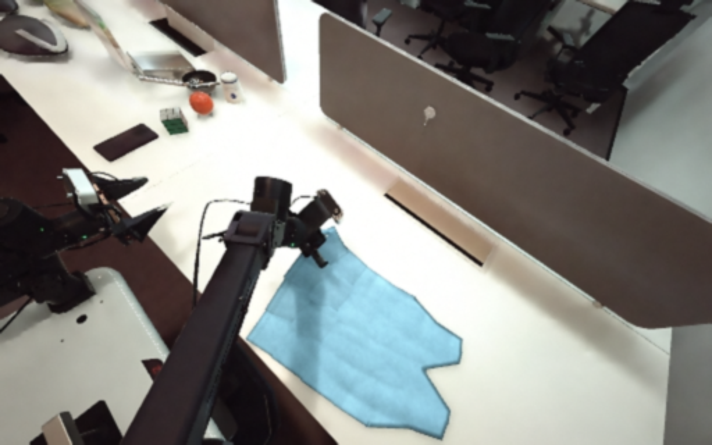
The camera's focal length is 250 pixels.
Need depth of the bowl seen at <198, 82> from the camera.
Maybe 0.899 metres.
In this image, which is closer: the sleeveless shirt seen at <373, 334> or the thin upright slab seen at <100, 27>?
The closer one is the sleeveless shirt.
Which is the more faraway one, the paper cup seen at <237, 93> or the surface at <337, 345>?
It would be the paper cup seen at <237, 93>.
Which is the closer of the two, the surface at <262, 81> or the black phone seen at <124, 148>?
It looks like the black phone seen at <124, 148> is nearer.
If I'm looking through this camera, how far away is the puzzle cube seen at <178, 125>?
About 0.816 metres from the camera.
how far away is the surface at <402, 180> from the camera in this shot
Somewhere near 0.859 metres.
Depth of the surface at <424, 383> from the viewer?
Approximately 0.560 metres.
